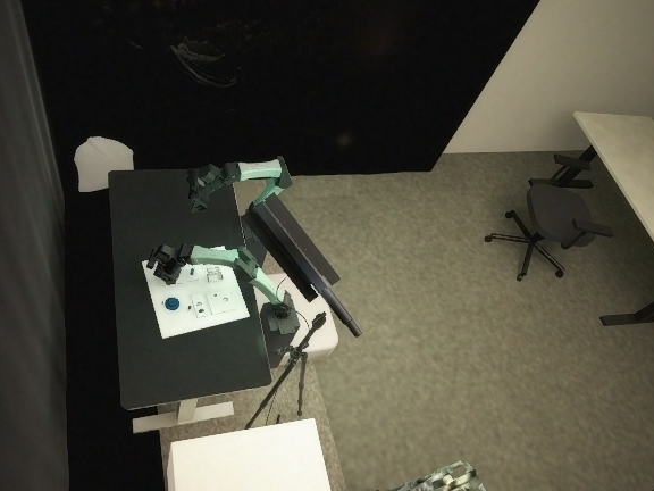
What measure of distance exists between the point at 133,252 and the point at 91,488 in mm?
1133

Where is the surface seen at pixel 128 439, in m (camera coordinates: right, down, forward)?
(-0.991, 0.968, 2.536)

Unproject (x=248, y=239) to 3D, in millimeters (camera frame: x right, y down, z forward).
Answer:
(-390, -31, 2527)

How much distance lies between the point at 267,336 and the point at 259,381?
0.257 m

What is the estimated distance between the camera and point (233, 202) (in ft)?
8.577

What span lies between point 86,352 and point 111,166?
3.748 ft

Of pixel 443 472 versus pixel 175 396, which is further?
pixel 443 472

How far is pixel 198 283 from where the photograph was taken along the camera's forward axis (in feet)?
7.533

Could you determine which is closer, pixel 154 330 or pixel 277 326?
pixel 154 330

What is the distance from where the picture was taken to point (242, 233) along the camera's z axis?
2.524 metres

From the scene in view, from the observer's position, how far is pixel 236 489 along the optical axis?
80.21 inches

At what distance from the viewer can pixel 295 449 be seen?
2.189 meters

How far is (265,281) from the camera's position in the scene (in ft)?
6.936

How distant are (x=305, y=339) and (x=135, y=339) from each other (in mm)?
713

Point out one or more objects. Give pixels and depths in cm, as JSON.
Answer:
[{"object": "off-white cloth", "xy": [101, 150], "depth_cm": 301.1}]

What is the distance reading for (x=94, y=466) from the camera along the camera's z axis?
2.429 metres

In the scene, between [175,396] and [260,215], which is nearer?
[260,215]

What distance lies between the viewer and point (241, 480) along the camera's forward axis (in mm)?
2061
